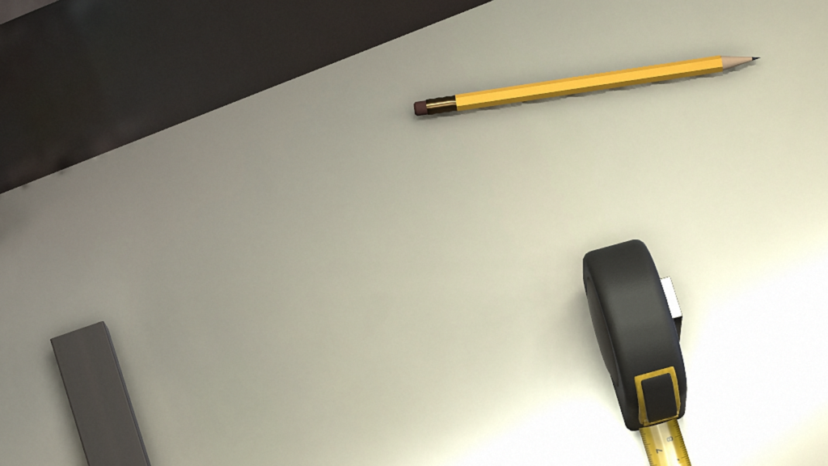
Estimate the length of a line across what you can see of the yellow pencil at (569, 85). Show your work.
Real size ≈ 16.4 cm
Edge pixels: (414, 109), (759, 57)
Size in pixels = √((759 - 414)² + (109 - 57)²) = 349 px
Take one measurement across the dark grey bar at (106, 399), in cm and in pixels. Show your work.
Real size ≈ 2.6 cm
Edge pixels: (72, 410), (128, 392)
Size in pixels = √((128 - 72)² + (410 - 392)²) = 59 px
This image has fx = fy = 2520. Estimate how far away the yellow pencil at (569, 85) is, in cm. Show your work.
Depth = focal length · real size / size in pixels = 2520 · 16.4 / 349 = 118.4 cm
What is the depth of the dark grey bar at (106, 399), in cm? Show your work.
Depth = focal length · real size / size in pixels = 2520 · 2.6 / 59 = 111.1 cm
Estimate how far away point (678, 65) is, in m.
1.184
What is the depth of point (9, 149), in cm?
120.4
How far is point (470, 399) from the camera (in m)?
1.146
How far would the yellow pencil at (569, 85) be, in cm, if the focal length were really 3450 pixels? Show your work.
Depth = focal length · real size / size in pixels = 3450 · 16.4 / 349 = 162.1 cm
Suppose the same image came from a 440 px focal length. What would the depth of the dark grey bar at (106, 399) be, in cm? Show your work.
Depth = focal length · real size / size in pixels = 440 · 2.6 / 59 = 19.4 cm
